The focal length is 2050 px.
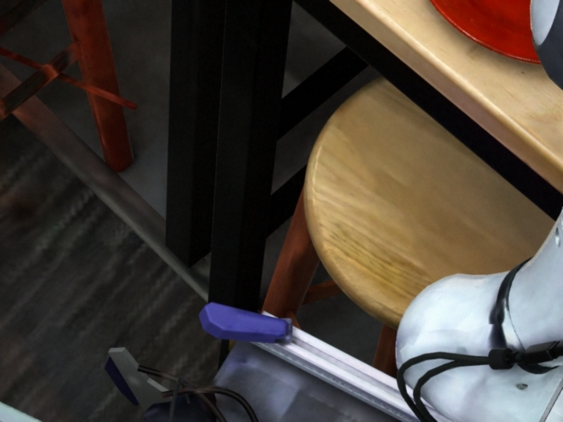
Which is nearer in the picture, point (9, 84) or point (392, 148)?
point (392, 148)

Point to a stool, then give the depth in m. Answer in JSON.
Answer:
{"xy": [88, 55], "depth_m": 2.578}

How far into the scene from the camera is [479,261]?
6.919 ft

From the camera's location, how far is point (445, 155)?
2.165 meters

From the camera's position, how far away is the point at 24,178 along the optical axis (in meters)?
2.843

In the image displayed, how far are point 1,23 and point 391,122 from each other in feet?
1.674

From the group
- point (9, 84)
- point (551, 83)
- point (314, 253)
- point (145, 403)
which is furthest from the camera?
point (9, 84)

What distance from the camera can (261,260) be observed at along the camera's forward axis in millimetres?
2624

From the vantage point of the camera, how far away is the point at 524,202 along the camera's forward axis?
2144 mm

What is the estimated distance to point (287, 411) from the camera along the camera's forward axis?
1.876 metres

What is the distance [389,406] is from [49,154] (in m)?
1.116

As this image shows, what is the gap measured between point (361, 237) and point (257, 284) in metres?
0.581

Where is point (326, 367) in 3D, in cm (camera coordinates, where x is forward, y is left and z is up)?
(187.0, -4.1, -14.3)

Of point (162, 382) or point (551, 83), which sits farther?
point (162, 382)

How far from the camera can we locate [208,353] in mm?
2741

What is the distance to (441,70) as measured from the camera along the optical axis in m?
1.849

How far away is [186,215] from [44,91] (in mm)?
364

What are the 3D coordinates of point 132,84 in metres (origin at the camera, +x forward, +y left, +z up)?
(2.927, 0.213, 0.180)
